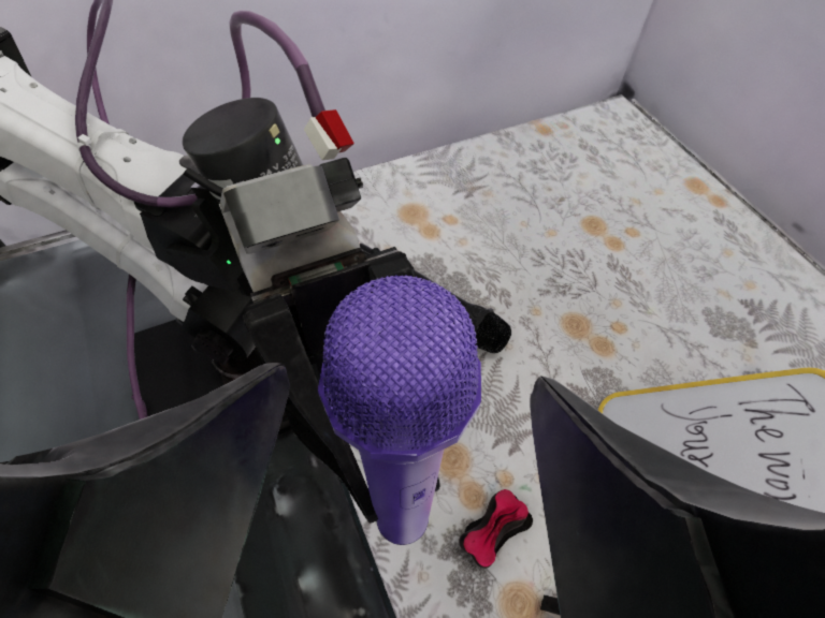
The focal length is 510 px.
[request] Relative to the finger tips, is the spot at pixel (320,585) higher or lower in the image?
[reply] In the image, the spot at pixel (320,585) appears lower than the finger tips.
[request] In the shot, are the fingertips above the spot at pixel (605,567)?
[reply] Yes.
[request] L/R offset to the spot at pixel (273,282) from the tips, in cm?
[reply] Seen from the wrist camera, the spot at pixel (273,282) is offset from the fingertips by 7.4 cm to the left.
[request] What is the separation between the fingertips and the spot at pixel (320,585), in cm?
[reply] The Euclidean distance from the gripper fingertips to the spot at pixel (320,585) is 43.0 cm.
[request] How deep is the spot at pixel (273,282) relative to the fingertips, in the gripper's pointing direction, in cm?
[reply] Only counting the approach direction, the spot at pixel (273,282) is forward of the fingertip plane by 9.4 cm.
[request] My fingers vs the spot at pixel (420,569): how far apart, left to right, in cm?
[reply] The horizontal offset in the image from the tool tip to the spot at pixel (420,569) is 0.6 cm to the right.
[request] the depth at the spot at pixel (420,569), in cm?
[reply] Seen from the camera, the spot at pixel (420,569) lies at a depth of 49.1 cm.
